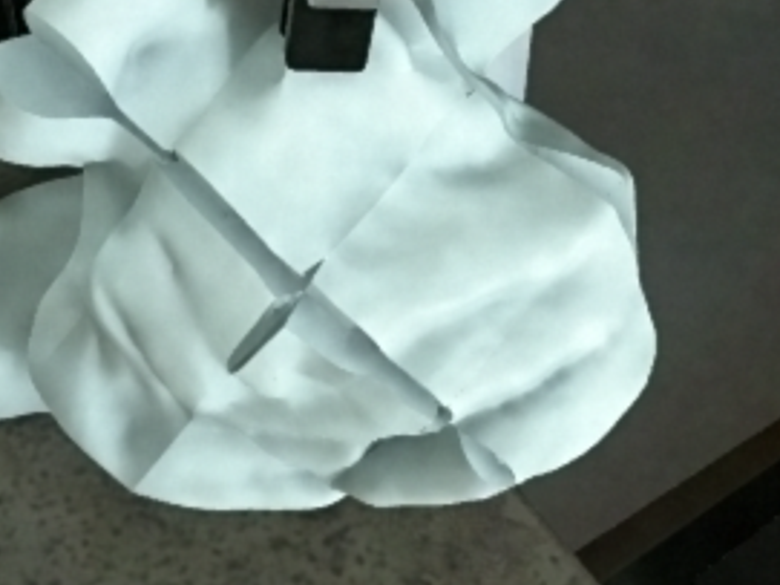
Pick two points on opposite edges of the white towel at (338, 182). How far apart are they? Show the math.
True span: about 20.5 cm
Endpoints: (23, 35), (655, 331)
Span in pixels = sqrt((655 - 23)^2 + (331 - 35)^2) = 698 px
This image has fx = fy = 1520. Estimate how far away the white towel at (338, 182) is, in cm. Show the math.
Depth = focal length * true span / span in pixels = 1520 * 20.5 / 698 = 44.6 cm
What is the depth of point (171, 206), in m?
0.423
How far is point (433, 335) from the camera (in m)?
0.432
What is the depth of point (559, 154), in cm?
46.0
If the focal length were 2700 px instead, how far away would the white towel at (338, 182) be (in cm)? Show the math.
Depth = focal length * true span / span in pixels = 2700 * 20.5 / 698 = 79.3 cm
